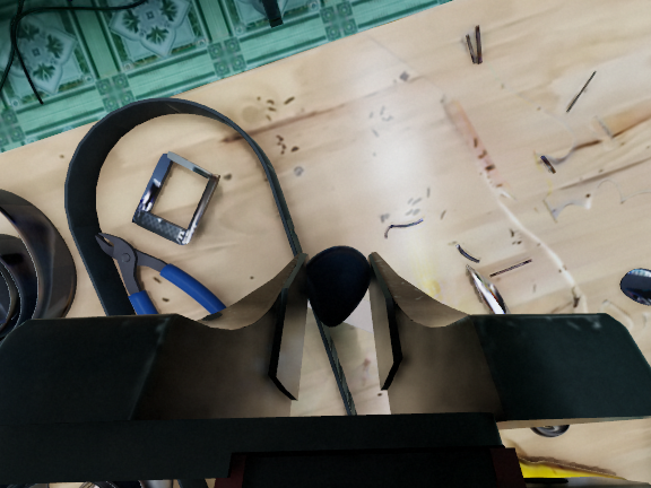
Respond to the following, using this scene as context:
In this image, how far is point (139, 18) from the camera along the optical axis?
732 millimetres

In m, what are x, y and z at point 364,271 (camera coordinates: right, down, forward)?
(0.020, 0.013, 0.135)

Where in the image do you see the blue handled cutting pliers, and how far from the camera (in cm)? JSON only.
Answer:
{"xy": [124, 249], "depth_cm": 21.9}

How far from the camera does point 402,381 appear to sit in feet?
0.277

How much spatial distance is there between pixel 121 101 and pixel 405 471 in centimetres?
96.9

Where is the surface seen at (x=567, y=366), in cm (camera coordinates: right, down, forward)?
(2.9, 1.4, 3.1)

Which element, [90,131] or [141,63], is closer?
[90,131]

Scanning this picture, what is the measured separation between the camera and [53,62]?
0.754 m

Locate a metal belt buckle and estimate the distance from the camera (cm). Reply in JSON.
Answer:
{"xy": [152, 192], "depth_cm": 21.7}

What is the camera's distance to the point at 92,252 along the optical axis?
216 millimetres

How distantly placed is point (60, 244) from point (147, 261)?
0.064 meters

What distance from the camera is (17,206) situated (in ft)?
0.707

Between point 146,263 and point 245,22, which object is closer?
point 146,263

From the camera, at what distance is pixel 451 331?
4.3 cm

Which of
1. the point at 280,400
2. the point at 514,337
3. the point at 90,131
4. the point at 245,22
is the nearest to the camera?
the point at 514,337

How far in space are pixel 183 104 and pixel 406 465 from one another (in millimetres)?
227

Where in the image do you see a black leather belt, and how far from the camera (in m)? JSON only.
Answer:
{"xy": [100, 137], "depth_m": 0.207}

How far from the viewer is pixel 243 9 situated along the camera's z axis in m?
0.717

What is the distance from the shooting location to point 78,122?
2.517 ft
